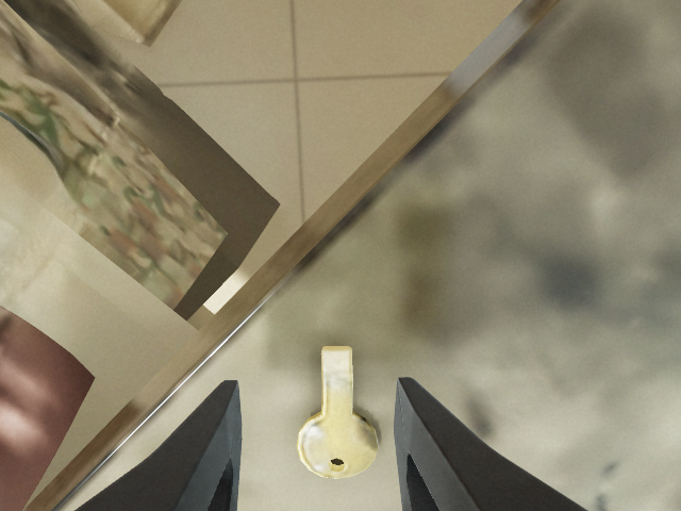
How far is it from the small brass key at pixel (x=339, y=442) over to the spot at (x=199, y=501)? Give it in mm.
60
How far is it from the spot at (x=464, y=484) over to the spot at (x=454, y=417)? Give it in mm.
21
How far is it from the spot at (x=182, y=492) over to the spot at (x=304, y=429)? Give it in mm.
64
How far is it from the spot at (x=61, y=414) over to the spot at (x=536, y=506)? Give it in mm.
426
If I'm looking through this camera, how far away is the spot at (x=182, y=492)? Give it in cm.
6.8
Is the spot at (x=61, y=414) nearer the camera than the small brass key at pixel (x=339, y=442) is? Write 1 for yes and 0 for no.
0
